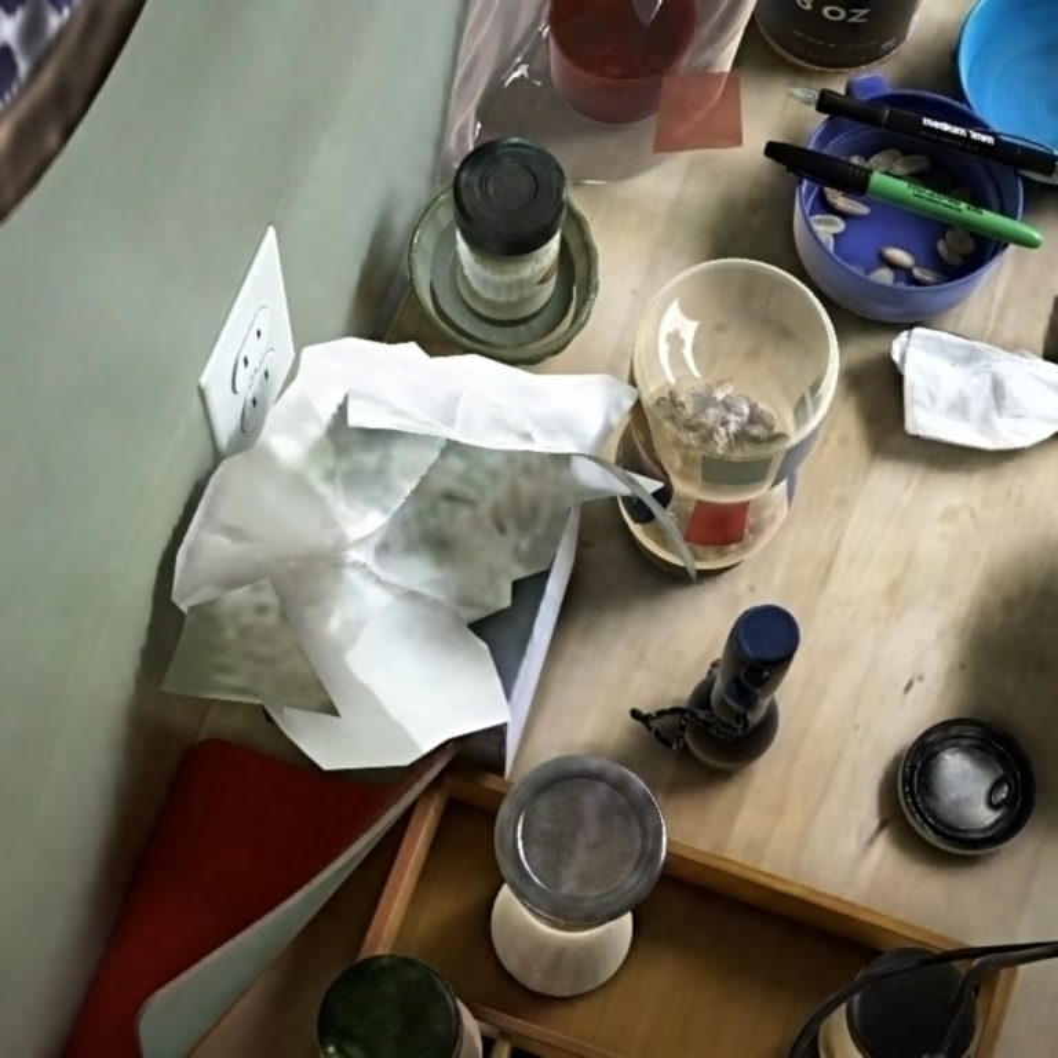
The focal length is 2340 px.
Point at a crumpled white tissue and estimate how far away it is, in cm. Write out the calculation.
Location: (415, 493)
Endpoints: (403, 765), (471, 354)
Apparent size = √((471 − 403)² + (765 − 354)²) = 417 px
Physical size ≈ 16.4 cm
Depth = focal length × physical size ÷ apparent size = 2340 × 16.4 ÷ 417 = 92.0 cm
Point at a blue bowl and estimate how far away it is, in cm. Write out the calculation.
Location: (818, 258)
Endpoints: (793, 232), (973, 291)
Apparent size = √((973 − 793)² + (291 − 232)²) = 189 px
Physical size ≈ 9.0 cm
Depth = focal length × physical size ÷ apparent size = 2340 × 9.0 ÷ 189 = 111.4 cm
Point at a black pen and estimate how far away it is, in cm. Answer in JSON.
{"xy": [976, 142], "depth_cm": 110.3}
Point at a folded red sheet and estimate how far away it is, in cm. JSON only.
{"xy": [194, 941], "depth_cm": 102.2}
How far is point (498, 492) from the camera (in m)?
0.912
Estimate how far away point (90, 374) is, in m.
0.711
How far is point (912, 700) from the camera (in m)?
1.073
